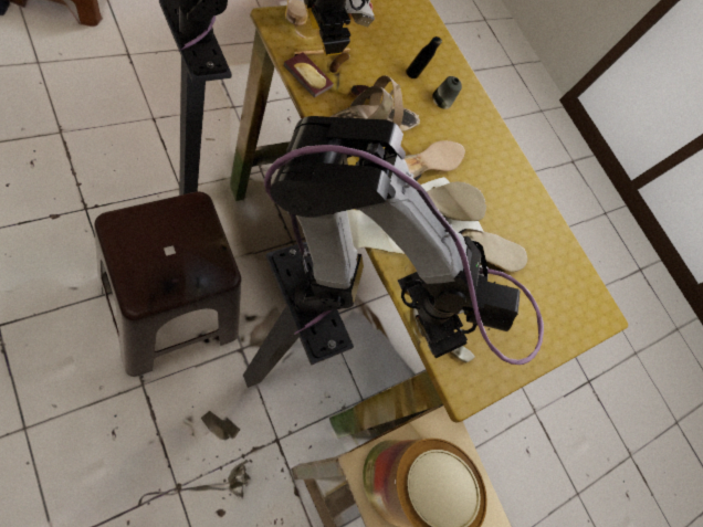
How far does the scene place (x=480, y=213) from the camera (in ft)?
3.384

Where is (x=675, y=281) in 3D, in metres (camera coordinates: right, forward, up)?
(1.498, 2.288, -0.081)

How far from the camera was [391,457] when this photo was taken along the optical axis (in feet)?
2.994

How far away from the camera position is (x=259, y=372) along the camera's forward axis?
4.259 ft

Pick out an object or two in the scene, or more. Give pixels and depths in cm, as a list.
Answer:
- pinkish-beige shoe sole [446,150]: 111.1 cm
- brown stool [197,234]: 118.2 cm
- dark grey cylinder [449,85]: 112.2 cm
- olive scrap [229,428]: 145.6 cm

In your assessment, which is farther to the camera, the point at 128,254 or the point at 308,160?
the point at 128,254

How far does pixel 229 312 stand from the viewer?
1.293 metres

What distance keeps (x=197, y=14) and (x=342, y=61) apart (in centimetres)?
33.4

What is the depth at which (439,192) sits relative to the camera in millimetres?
1020

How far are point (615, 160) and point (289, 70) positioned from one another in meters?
1.930

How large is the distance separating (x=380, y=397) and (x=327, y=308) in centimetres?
48.4

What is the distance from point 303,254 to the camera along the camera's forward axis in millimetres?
693

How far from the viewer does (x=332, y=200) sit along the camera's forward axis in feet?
1.659

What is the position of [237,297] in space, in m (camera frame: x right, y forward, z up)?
(-0.284, 1.231, -0.085)

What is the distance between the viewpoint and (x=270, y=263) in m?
0.869

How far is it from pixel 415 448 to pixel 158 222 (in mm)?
762

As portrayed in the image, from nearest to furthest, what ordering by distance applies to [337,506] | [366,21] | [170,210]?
[366,21], [170,210], [337,506]

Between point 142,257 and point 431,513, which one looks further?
point 142,257
